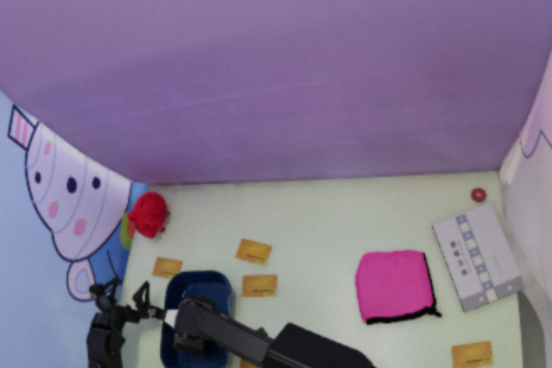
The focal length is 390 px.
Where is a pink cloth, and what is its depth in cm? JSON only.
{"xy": [393, 296], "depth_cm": 81.3}
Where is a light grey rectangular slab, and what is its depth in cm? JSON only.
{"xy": [481, 282], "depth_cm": 79.0}
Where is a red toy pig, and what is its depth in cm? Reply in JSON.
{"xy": [155, 207], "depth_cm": 96.1}
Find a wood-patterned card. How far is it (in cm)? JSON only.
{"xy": [467, 353], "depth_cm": 72.1}
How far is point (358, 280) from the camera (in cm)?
84.7
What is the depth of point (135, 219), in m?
0.937
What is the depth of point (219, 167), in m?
0.925
